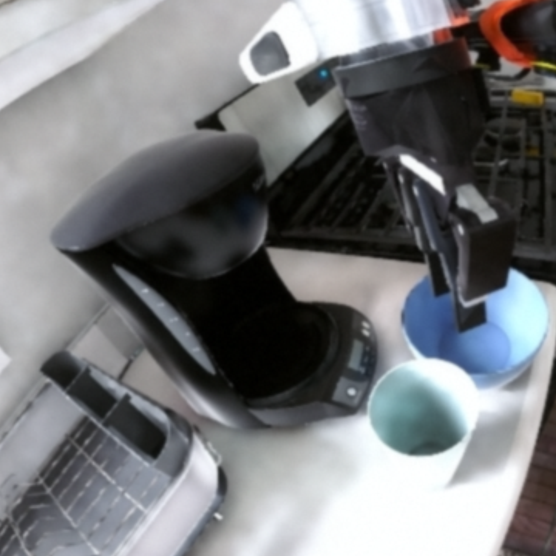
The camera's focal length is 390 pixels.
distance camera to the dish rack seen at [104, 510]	16.0 inches
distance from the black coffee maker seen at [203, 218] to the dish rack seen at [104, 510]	15.5 inches
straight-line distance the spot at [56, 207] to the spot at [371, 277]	19.9 inches
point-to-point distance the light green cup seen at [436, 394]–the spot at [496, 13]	11.6 inches
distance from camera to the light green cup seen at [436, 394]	12.7 inches
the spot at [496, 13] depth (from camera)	5.5 inches
